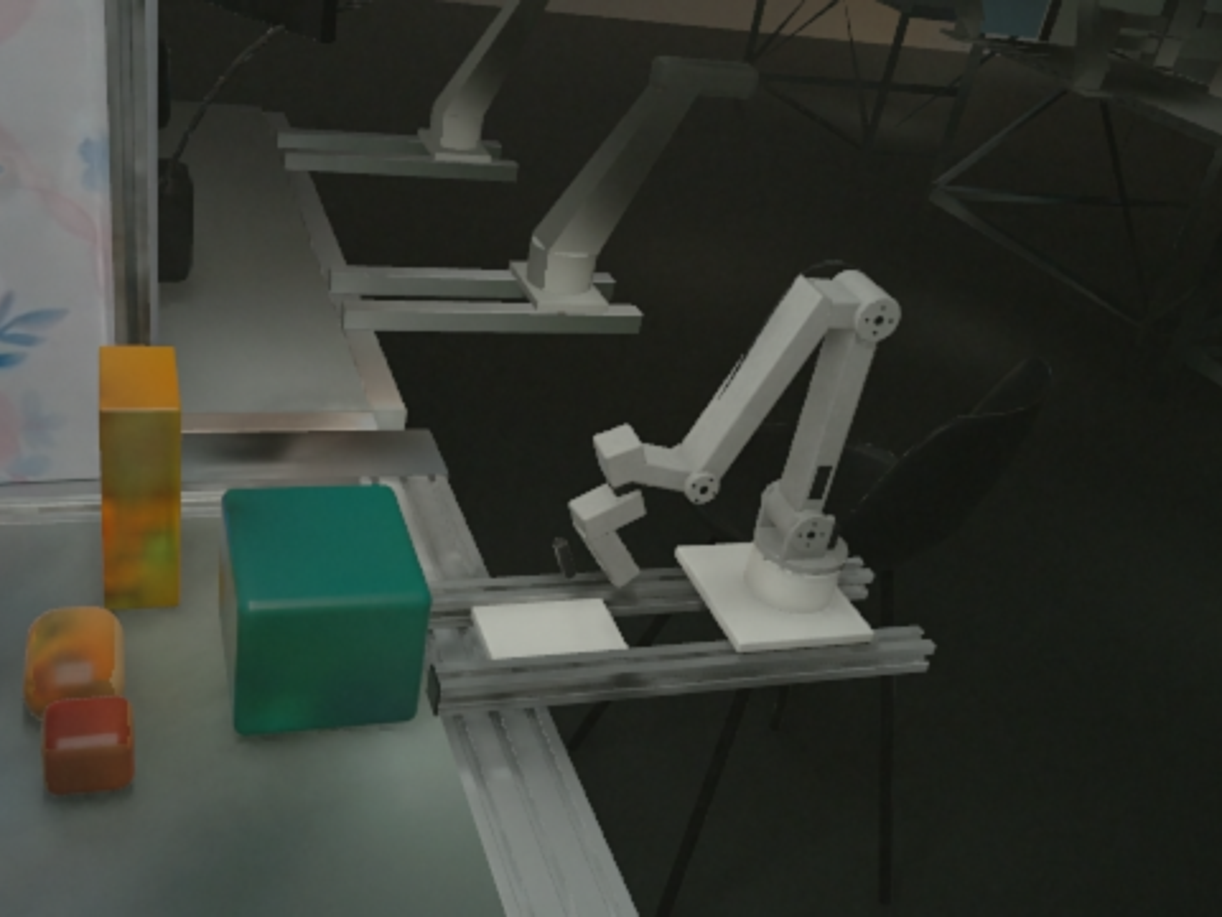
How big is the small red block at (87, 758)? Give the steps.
Physical size: about 6.3 cm
Endpoints: (87, 697), (87, 792)
Size in the image = 792 - 697 = 95 px
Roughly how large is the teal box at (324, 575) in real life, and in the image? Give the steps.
Physical size: about 19.1 cm
Endpoints: (322, 486), (328, 727)
Size in the image = sqrt((328 - 322)^2 + (727 - 486)^2) = 241 px
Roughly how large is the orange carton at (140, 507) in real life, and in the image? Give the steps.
Physical size: about 21.5 cm
Endpoints: (140, 347), (140, 608)
Size in the image = 608 - 347 = 261 px
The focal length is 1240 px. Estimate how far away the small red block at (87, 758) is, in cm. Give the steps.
Depth = focal length * physical size / size in the image = 1240 * 6.3 / 95 = 82.2 cm
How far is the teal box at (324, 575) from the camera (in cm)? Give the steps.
Depth = focal length * physical size / size in the image = 1240 * 19.1 / 241 = 98.3 cm
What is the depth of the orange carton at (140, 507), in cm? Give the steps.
Depth = focal length * physical size / size in the image = 1240 * 21.5 / 261 = 102.1 cm
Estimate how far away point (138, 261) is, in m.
1.036
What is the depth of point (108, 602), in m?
1.014
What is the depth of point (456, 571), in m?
1.142
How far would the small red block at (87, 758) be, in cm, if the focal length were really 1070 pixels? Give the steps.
Depth = focal length * physical size / size in the image = 1070 * 6.3 / 95 = 71.0 cm
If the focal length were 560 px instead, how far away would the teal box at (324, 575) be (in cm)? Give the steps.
Depth = focal length * physical size / size in the image = 560 * 19.1 / 241 = 44.4 cm
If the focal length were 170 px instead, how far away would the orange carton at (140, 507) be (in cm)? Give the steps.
Depth = focal length * physical size / size in the image = 170 * 21.5 / 261 = 14.0 cm
